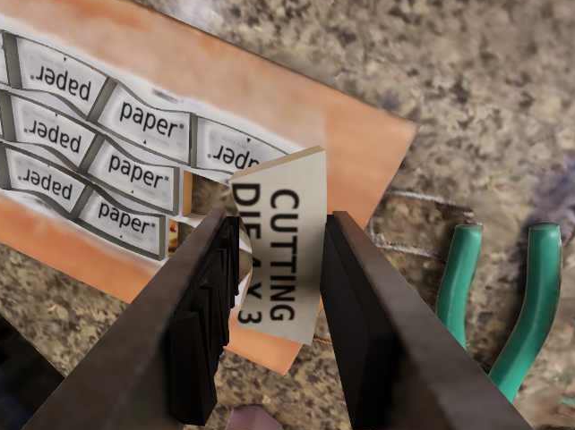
forward reach from fingertips to the green handled pliers @ x=509, y=360:
4.8 centimeters
TCP correction for the green handled pliers @ x=509, y=360:
12.3 centimeters right / 8.8 centimeters down
